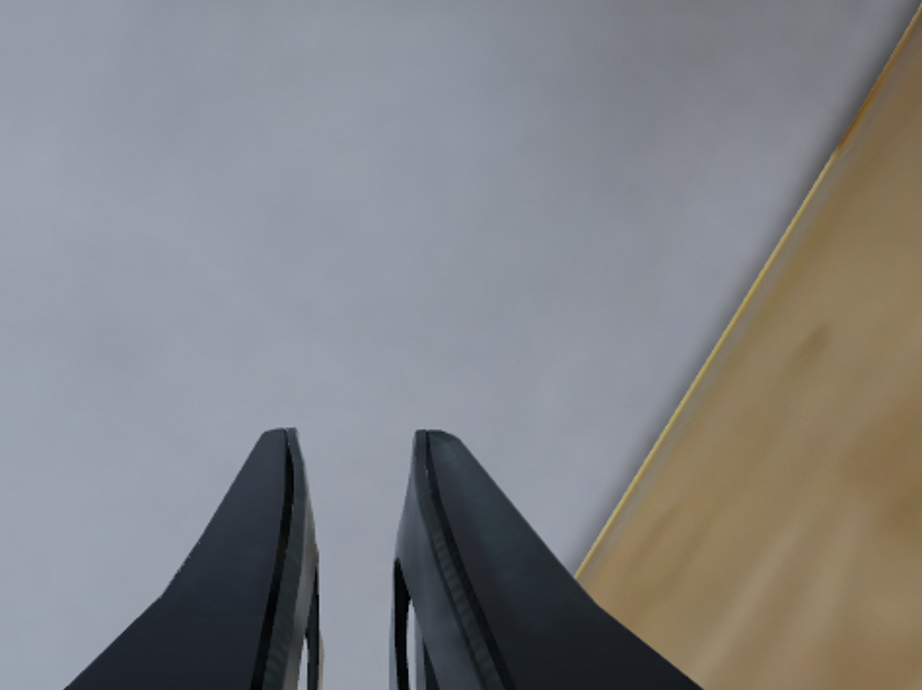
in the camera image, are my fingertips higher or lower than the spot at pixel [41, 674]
Higher
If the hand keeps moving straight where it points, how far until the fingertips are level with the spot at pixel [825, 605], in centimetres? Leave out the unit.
22.7
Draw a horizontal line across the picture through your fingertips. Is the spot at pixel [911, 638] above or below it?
Below
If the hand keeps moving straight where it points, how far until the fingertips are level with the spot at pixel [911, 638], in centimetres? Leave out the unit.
20.0
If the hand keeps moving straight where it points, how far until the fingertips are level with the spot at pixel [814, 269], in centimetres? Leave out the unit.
34.1
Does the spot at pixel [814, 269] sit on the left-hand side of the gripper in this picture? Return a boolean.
False
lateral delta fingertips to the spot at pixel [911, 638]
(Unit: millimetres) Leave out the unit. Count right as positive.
229
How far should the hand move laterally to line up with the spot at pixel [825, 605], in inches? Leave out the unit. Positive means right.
8.3
